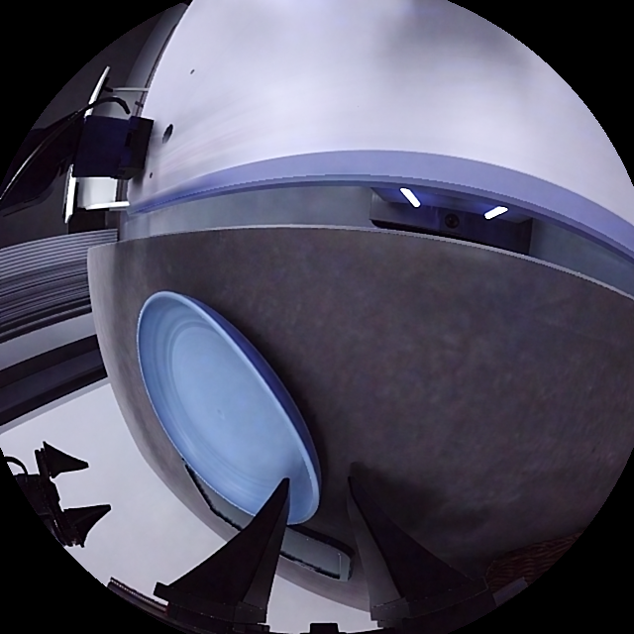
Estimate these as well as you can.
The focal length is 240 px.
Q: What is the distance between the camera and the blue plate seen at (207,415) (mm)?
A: It's roughly 175 millimetres from the lens.
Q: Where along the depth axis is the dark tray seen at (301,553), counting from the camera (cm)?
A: I'd estimate 19.1 centimetres.
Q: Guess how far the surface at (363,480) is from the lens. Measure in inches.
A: Around 4.6 inches.
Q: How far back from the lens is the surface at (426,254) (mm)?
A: About 78 millimetres.
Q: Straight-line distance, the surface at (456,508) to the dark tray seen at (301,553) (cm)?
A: I get 23.2 centimetres.
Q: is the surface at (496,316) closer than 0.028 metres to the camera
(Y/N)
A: N
